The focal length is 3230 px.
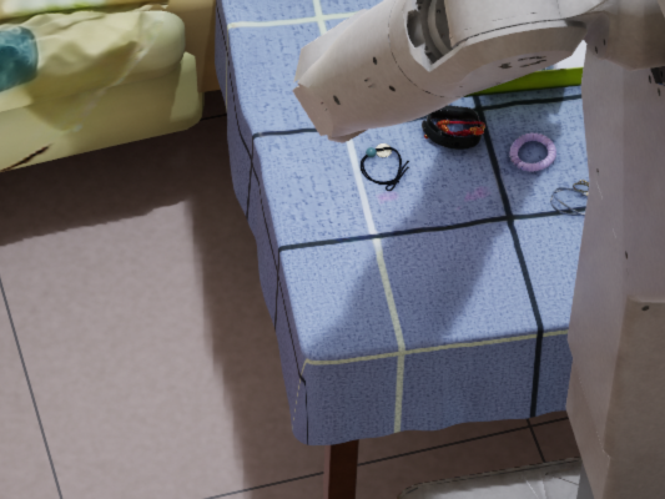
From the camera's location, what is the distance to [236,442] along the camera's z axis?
4089mm

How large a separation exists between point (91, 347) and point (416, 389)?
658 millimetres

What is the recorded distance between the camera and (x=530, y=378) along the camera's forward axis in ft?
12.062

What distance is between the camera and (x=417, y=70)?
291.1cm

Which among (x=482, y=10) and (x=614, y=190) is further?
(x=614, y=190)

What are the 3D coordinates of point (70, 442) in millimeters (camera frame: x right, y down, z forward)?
(-331, 243, 4082)

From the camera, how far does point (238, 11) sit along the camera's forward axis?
12.761ft

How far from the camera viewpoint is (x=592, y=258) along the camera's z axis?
10.599 ft

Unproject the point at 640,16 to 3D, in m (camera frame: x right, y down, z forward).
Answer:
(0.265, -0.200, 2.787)

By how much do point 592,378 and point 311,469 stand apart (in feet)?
2.700

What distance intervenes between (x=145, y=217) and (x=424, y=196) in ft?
2.232

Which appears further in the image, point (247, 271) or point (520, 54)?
point (247, 271)

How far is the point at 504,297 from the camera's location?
3.637 metres

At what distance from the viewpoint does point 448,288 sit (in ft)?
11.950

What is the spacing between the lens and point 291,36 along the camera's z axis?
3.870 m

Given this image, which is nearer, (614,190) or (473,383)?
(614,190)

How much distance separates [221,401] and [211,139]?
1.427 feet
